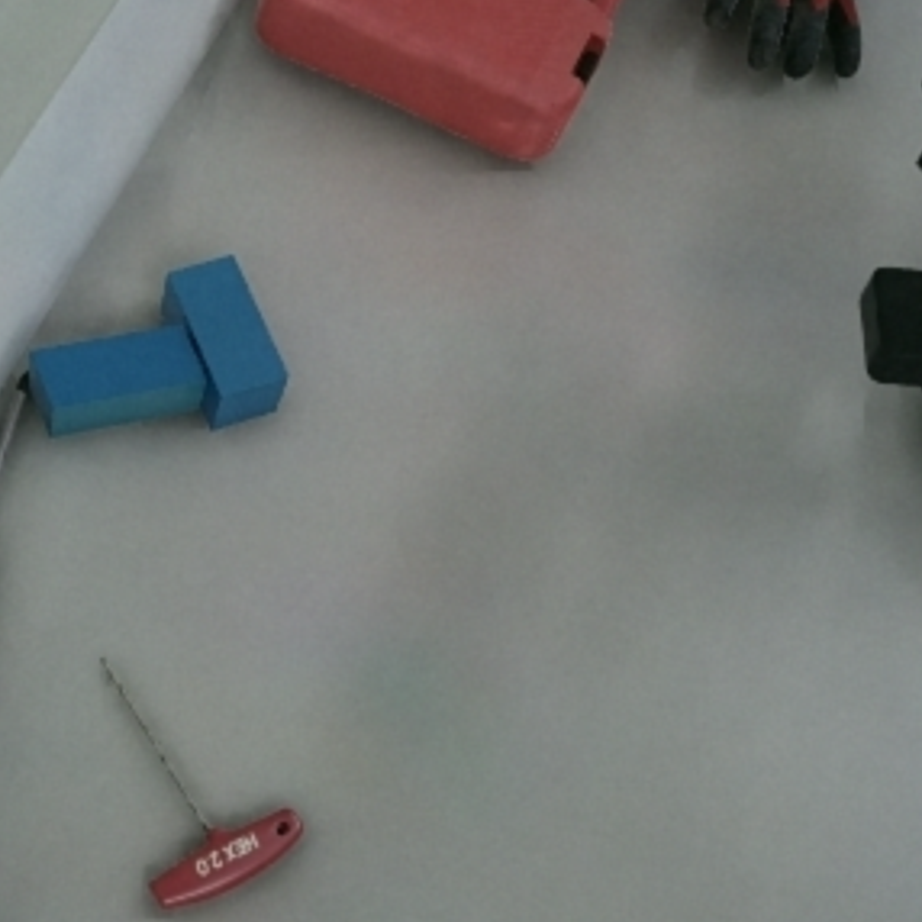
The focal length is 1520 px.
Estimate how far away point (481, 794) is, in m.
0.76
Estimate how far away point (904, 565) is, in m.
0.86
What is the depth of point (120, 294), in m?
0.86
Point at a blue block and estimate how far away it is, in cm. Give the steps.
Location: (233, 362)
Opposite edges: (191, 264), (256, 418)
Size in the image = √((256 − 191)² + (418 − 264)²) = 167 px
Physical size ≈ 9.0 cm
Depth = focal length × physical size / size in the image = 1520 × 9.0 / 167 = 81.9 cm
